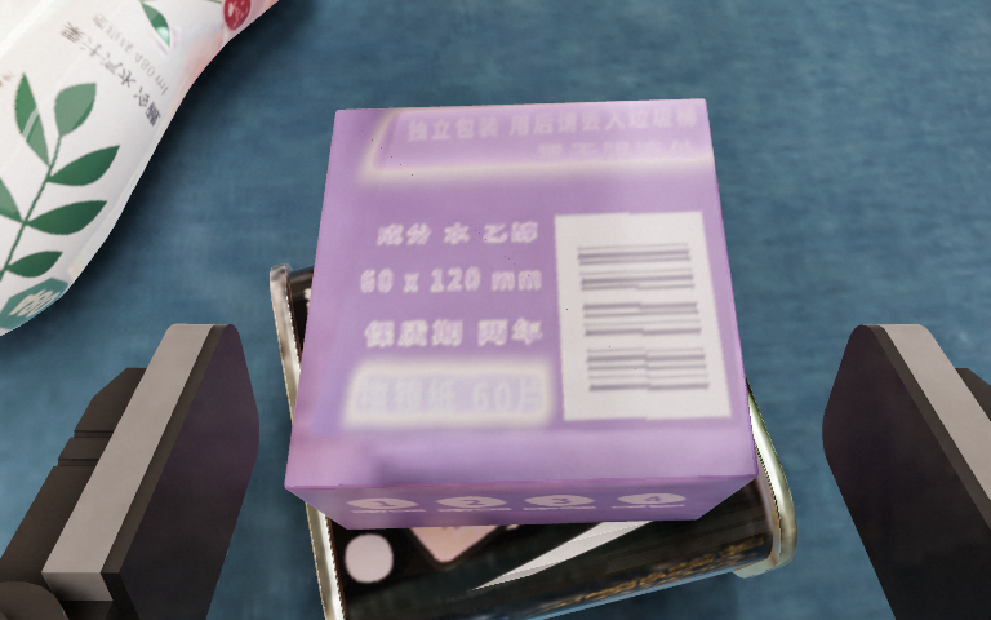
- grip width for the purple box: 2.7 inches
- the purple box camera range: 5.2 inches
